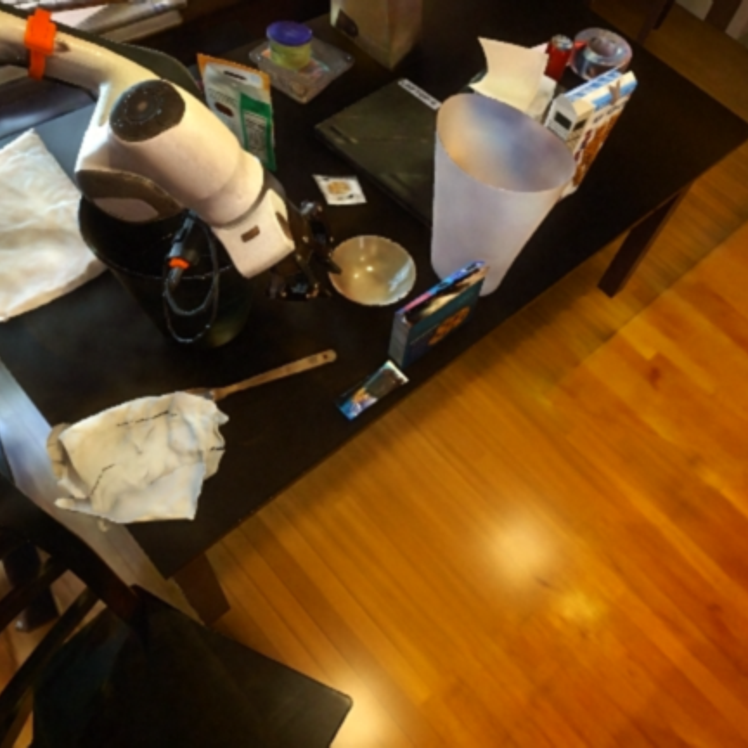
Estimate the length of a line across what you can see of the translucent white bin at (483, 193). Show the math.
Physical size ~ 30.5 cm
Opposite edges: (431, 250), (526, 114)
Size in pixels = sqrt((526 - 431)**2 + (250 - 114)**2) = 166 px
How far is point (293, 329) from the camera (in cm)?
126.5
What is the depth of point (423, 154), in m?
1.513
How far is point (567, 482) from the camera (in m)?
2.033
